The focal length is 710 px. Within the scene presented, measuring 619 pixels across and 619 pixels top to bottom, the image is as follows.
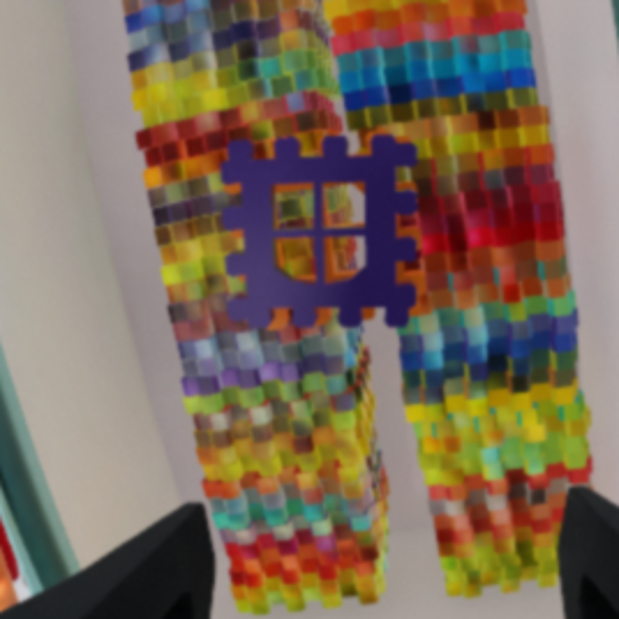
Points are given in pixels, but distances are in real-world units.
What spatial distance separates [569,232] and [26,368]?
164 millimetres

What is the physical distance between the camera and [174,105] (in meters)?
0.18

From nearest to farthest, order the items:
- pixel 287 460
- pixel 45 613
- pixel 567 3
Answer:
pixel 45 613, pixel 567 3, pixel 287 460

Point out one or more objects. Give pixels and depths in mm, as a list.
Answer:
- blue packed tile (442, 86): 171 mm

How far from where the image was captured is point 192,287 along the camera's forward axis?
186mm

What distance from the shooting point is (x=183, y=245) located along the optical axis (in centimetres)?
18.4

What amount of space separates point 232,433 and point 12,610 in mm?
132

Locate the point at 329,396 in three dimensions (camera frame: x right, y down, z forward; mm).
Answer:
(5, 24, 193)

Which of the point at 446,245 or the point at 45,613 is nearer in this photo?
the point at 45,613

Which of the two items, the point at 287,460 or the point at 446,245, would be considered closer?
the point at 446,245

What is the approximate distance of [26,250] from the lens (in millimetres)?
184

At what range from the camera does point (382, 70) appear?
168 millimetres

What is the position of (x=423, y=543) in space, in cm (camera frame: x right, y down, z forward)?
(4.0, 8.2, 23.5)

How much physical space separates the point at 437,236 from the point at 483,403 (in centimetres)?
4.6

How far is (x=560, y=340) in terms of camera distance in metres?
0.17

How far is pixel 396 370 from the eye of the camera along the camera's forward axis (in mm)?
233

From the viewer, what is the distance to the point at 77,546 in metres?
0.18

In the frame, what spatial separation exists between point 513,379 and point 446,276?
0.03 meters
